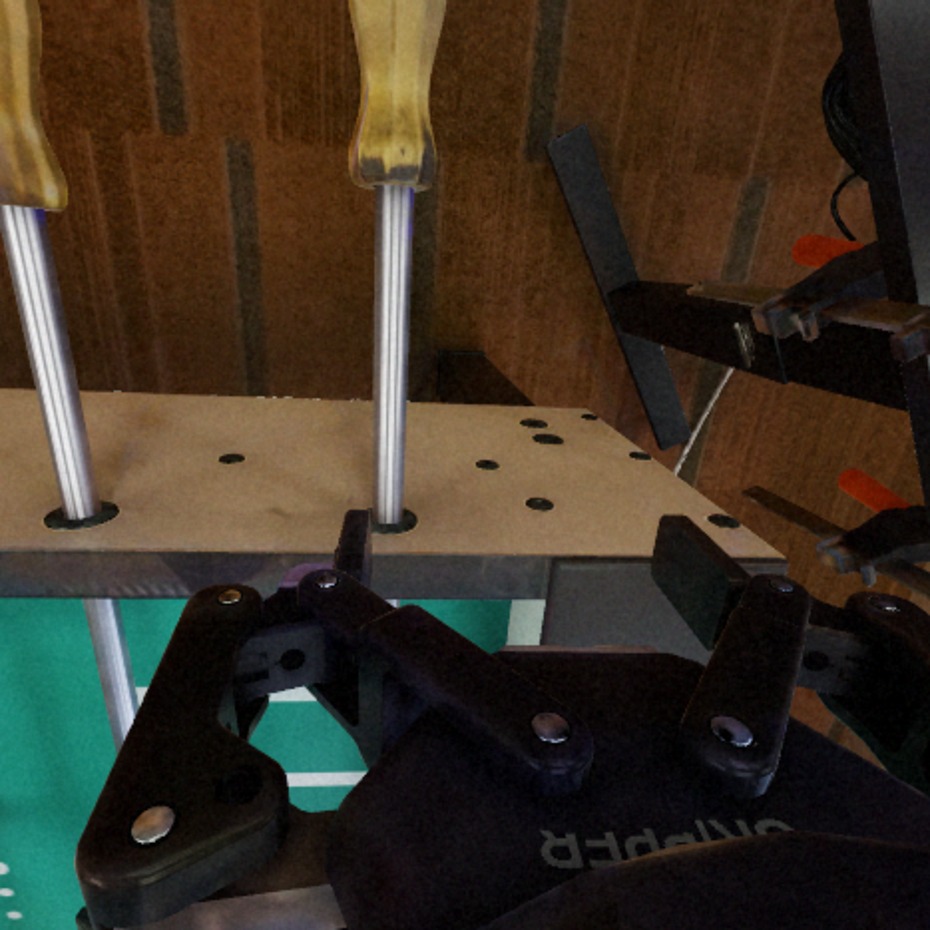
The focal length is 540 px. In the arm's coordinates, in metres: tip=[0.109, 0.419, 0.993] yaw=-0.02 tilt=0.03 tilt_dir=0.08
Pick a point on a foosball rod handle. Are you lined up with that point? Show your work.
Foosball rod handle: at (18, 190)
Spot straight below the gripper: (414, 309)
Offset right in the picture ≈ -0.179 m
Offset up in the picture ≈ 0.094 m
Picture right, in the arm's axes = (cos(yaw), sin(yaw)) = (cos(-0.02), sin(-0.02)) = (1.000, -0.020)
Picture up, in the arm's axes = (-sin(yaw), cos(yaw)) = (0.020, 1.000)
Move = offset right · picture right + offset up · picture up = -0.179 · (1.000, -0.020) + 0.094 · (0.020, 1.000) = (-0.177, 0.098) m
Target = tip + move = (0.109, 0.419) + (-0.177, 0.098) = (-0.068, 0.517) m
Length of the move = √((-0.177)² + 0.098²) = 0.202 m
Lined up (within 0.02 m)? 0.202 ≥ 0.02, so no
